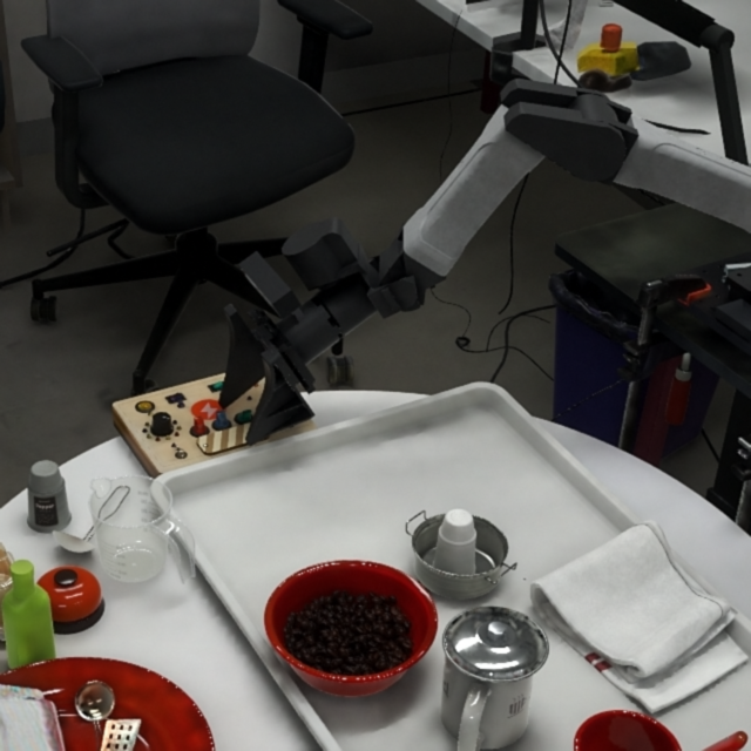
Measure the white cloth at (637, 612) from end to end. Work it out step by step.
Physical size ≈ 17.0 cm
Edges: (584, 554), (704, 686)
Size in the image = sqrt((704 - 584)^2 + (686 - 554)^2) = 178 px
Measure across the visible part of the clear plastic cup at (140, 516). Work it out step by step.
Physical size ≈ 10.6 cm
Edges: (139, 475), (143, 580)
Size in the image = sqrt((143 - 139)^2 + (580 - 475)^2) = 105 px
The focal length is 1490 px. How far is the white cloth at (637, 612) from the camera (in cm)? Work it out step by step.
Distance = focal length * physical size / size in the image = 1490 * 17.0 / 178 = 142.3 cm
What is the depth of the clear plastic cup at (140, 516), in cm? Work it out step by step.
Distance = focal length * physical size / size in the image = 1490 * 10.6 / 105 = 150.4 cm
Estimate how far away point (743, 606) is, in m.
1.526
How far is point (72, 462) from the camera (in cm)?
166.6
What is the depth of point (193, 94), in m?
3.086
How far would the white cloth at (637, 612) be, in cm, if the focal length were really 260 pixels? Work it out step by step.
Distance = focal length * physical size / size in the image = 260 * 17.0 / 178 = 24.8 cm
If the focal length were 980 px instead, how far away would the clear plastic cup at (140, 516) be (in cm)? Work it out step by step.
Distance = focal length * physical size / size in the image = 980 * 10.6 / 105 = 98.9 cm
